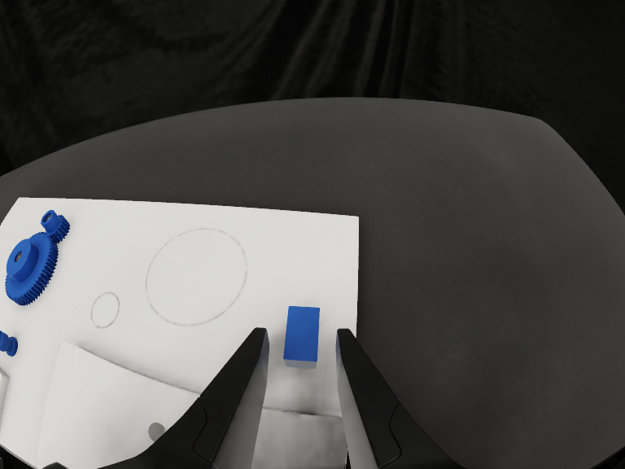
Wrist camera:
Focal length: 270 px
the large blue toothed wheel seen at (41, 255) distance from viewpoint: 13.0 cm
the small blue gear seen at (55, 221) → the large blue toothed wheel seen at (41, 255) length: 2.9 cm
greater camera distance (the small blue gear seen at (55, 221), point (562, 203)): Point (562, 203)
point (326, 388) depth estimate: 10.5 cm
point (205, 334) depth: 11.9 cm
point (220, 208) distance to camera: 16.8 cm
